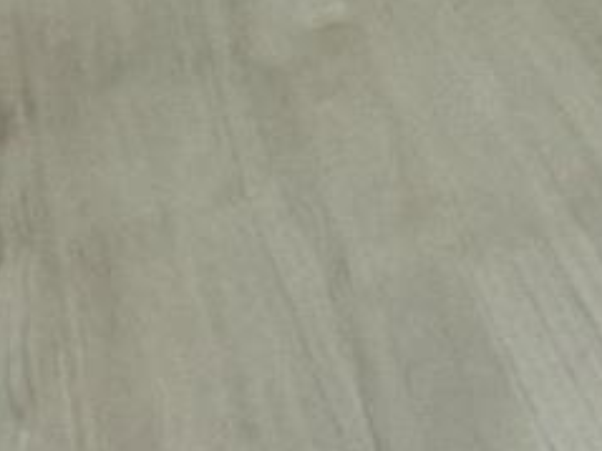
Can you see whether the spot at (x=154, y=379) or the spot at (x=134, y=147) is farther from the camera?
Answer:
Checking the spot at (x=154, y=379) against the spot at (x=134, y=147), the farther from the camera turns out to be the spot at (x=134, y=147).
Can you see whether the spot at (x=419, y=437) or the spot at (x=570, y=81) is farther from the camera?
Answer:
Checking the spot at (x=419, y=437) against the spot at (x=570, y=81), the farther from the camera turns out to be the spot at (x=570, y=81).
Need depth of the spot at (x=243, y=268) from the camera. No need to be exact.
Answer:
The distance between the lens and the spot at (x=243, y=268) is 37 centimeters.
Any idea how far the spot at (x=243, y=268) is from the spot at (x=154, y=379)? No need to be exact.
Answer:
distance from the spot at (x=243, y=268) to the spot at (x=154, y=379) is roughly 5 centimeters
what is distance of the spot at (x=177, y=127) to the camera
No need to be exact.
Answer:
The estimated depth of the spot at (x=177, y=127) from the camera is 43 centimeters.
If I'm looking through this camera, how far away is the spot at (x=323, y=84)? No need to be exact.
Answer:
In camera coordinates, the spot at (x=323, y=84) has a depth of 42 centimeters.
